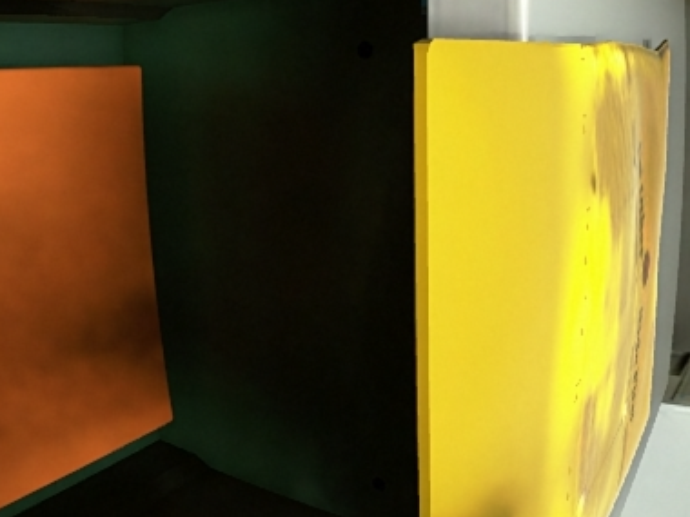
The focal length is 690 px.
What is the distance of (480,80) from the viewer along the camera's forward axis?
0.354ft

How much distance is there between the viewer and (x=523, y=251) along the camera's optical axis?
0.421 ft

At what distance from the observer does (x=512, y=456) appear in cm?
14.0

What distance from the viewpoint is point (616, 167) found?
199mm

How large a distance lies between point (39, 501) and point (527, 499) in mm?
365

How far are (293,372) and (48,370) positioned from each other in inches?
5.59

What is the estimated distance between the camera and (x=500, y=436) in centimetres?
13.1

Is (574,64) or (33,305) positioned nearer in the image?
(574,64)

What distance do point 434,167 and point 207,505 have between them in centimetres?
38.4

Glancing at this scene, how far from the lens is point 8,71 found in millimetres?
314

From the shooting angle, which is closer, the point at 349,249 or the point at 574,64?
the point at 574,64

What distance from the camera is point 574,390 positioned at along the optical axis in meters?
0.181

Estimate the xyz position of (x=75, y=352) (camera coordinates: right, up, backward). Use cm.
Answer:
(-15.5, -5.6, -37.3)

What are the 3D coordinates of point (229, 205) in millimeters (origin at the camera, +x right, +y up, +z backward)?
(-68, 30, -399)

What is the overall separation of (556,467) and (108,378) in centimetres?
29.6

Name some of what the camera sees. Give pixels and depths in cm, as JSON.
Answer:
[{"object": "yellow padded envelope", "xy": [522, 178], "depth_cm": 12.4}]

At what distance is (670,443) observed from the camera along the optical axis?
0.610m

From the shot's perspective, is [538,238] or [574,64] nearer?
[538,238]
